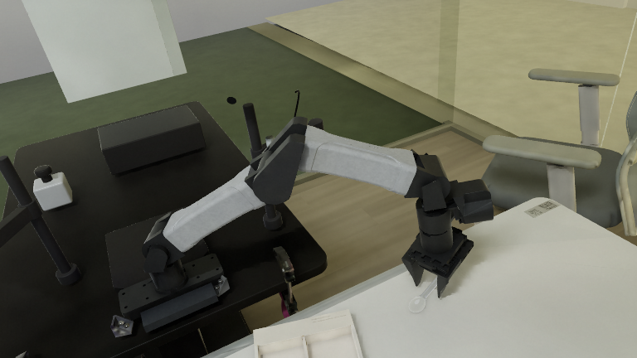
How far from the camera would you say the surface at column 38, row 343 is in millimeters? Reply in plain English. 835 mm, roughly.
dist the clear plastic spoon near column 415, row 305 to the surface at column 487, row 229 in millimeters? Reply in plain English. Straight line: 284 mm.
the depth at the clear plastic spoon near column 415, row 305 in millimeters? Reply in plain English. Looks like 836 mm.
From where this photo was taken, how far away is the surface at column 556, row 231 in millimeters? Reply in plain English. 963 mm, roughly.
Depth reading at the surface at column 487, row 229 in millimeters? Reply in plain English. Around 993 mm.
Camera-to-surface at column 347, row 248 range in millimeters? Reply in plain English. I'd say 2064 mm.
The surface at column 221, row 238 or the surface at column 586, row 194: which one is nearer the camera? Reply in plain English. The surface at column 221, row 238 is the nearer one.
What's the distance to the surface at column 378, row 227 from the camera position in millimeters? Reply in plain English. The surface at column 378, row 227 sits about 2166 mm away.
